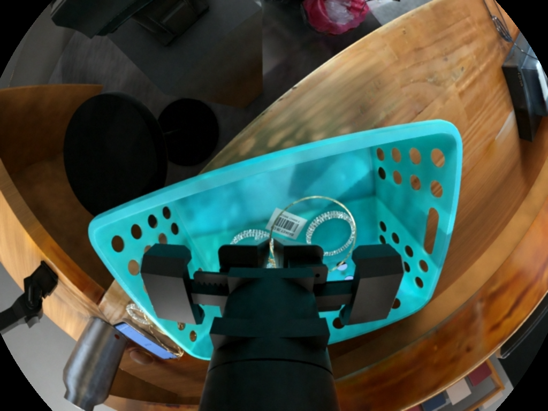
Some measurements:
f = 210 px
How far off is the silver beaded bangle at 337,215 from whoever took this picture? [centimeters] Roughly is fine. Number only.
24

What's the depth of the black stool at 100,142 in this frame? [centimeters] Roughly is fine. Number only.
39

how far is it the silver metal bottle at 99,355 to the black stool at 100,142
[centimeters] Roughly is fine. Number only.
54

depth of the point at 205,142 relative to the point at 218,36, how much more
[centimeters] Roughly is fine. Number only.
92

